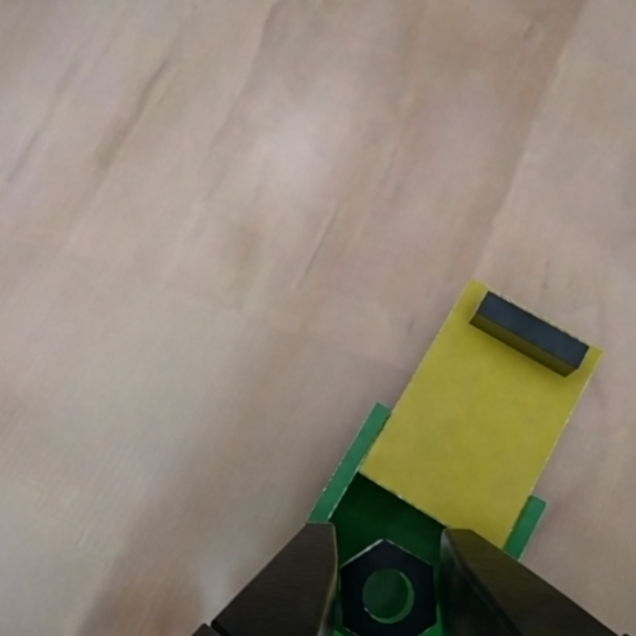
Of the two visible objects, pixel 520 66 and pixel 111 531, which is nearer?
pixel 111 531

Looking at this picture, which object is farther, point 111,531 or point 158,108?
point 158,108

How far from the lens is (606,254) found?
0.584ft

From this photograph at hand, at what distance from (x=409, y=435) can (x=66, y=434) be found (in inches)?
3.23

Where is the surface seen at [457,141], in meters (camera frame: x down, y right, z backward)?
(-0.045, 0.036, -0.187)

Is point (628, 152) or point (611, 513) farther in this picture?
point (628, 152)

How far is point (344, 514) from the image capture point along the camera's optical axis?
157 mm

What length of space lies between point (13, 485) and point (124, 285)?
5.2cm

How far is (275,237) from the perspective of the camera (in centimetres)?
18.0

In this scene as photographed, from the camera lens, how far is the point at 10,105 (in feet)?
0.627

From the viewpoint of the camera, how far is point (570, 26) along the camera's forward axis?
198mm

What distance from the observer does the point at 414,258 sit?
0.584ft

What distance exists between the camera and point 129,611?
6.08 inches

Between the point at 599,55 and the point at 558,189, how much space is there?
0.139 ft

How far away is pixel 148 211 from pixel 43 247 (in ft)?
0.089

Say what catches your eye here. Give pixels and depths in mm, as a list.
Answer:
- nut [424, 600]: 100 mm

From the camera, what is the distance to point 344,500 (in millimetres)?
158

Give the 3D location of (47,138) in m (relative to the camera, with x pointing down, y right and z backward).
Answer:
(-0.046, -0.070, -0.188)
